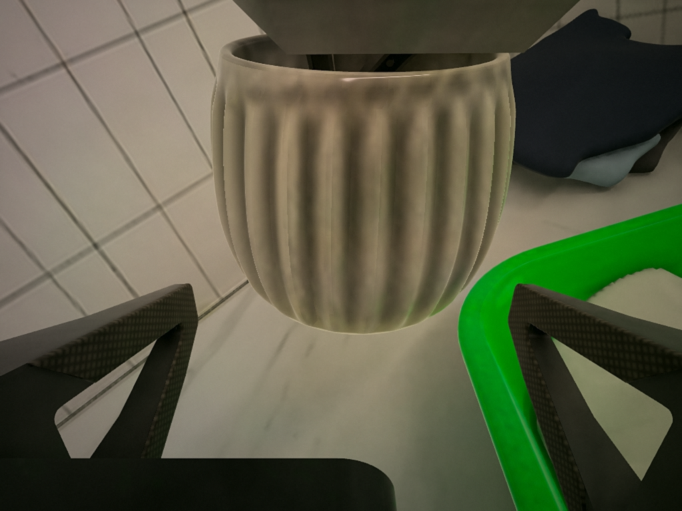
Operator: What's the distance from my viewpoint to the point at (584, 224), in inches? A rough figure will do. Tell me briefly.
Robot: From where the picture was taken, the point at (584, 224) is about 17in away.
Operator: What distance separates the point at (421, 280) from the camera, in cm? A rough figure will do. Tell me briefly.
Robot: Along the camera's viewing axis, the point at (421, 280) is 12cm out.
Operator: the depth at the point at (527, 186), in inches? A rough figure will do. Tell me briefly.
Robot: The camera sees the point at (527, 186) at a depth of 20in.
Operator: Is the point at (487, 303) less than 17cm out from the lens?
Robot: no
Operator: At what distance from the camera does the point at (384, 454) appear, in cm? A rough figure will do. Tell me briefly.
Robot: Along the camera's viewing axis, the point at (384, 454) is 31cm out.
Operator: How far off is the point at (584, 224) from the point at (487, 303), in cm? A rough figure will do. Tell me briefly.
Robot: Taking depth into account, the point at (487, 303) and the point at (584, 224) are 23cm apart.
